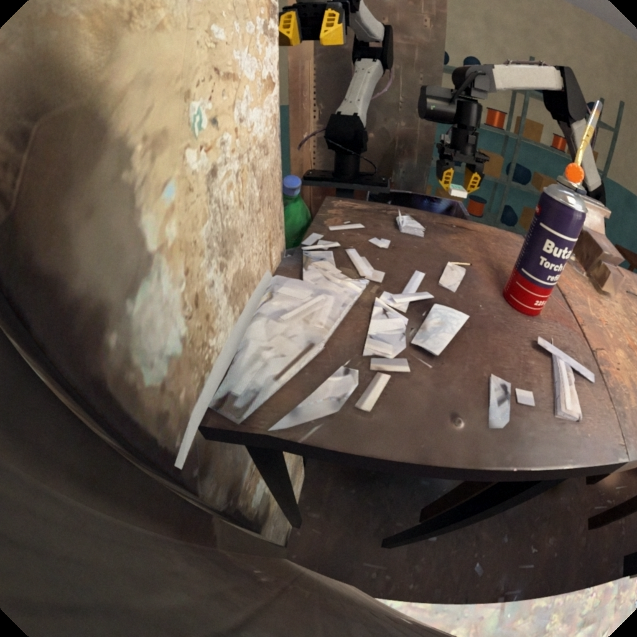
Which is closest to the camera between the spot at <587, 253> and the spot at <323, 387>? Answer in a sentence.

The spot at <323, 387> is nearer the lens.

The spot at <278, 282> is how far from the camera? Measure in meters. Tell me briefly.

About 0.334 m.

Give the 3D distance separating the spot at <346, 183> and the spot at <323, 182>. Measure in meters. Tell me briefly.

Close to 0.055 m.

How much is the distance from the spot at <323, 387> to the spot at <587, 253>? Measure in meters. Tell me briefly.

About 0.574 m.

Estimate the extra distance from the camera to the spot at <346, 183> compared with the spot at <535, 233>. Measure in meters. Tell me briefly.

Roughly 0.354 m.

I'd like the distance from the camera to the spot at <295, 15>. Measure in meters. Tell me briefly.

Maybe 0.254 m.

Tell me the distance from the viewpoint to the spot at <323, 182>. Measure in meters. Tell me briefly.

Roughly 0.637 m.

